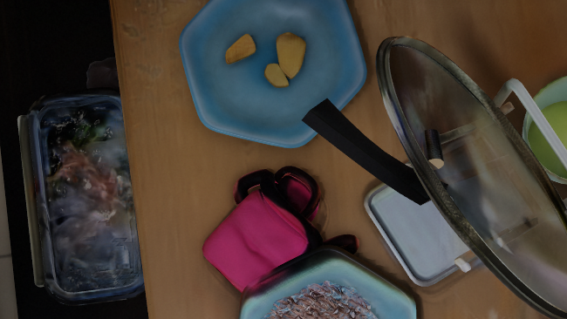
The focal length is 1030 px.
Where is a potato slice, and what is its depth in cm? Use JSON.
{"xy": [290, 61], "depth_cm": 118.5}
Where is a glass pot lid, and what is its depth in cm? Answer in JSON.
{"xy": [434, 91], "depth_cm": 99.0}
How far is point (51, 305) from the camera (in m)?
1.96
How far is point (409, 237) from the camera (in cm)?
115.6
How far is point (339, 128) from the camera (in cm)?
93.4
